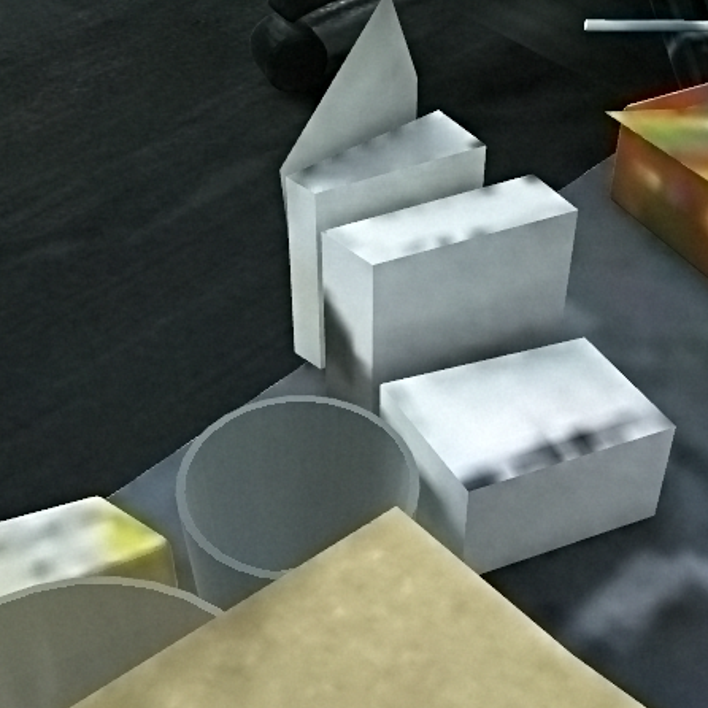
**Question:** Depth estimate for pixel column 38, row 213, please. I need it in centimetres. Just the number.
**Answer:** 93.8

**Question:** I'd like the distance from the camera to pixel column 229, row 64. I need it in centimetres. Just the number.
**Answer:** 107.6

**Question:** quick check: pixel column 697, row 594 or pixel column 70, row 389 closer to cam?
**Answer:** pixel column 697, row 594

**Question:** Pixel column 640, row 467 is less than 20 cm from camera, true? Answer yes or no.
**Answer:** No

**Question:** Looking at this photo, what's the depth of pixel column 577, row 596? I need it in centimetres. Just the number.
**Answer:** 51.8

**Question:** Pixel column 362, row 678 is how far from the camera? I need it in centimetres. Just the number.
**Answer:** 35.6

